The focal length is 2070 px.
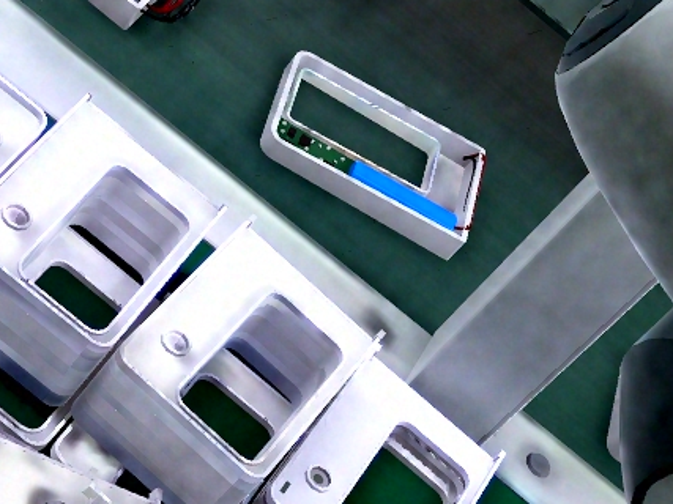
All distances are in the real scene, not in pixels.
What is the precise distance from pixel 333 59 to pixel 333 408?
0.211m

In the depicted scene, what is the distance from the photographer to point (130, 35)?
34.25 inches

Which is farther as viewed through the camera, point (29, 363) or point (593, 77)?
point (29, 363)

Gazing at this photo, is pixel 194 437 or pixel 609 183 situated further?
pixel 194 437

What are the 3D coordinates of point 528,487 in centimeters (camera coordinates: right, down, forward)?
(7.7, 9.4, 82.6)

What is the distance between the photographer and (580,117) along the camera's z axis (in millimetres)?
491

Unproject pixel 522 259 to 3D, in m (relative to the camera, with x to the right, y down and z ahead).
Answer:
(0.069, 0.003, 0.769)

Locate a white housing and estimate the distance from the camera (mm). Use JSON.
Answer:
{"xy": [448, 210], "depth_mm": 910}

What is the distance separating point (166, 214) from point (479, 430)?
156 millimetres

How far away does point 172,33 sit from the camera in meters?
0.885

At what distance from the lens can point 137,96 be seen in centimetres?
84.0

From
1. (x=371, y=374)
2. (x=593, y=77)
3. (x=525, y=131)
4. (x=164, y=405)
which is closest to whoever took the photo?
(x=593, y=77)

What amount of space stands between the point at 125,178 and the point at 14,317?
7.9 centimetres

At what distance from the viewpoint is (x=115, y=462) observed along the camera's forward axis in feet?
2.384

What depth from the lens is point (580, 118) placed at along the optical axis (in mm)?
492

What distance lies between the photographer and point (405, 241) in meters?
0.885

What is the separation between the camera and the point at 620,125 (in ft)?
1.575

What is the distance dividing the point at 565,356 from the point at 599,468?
0.359ft
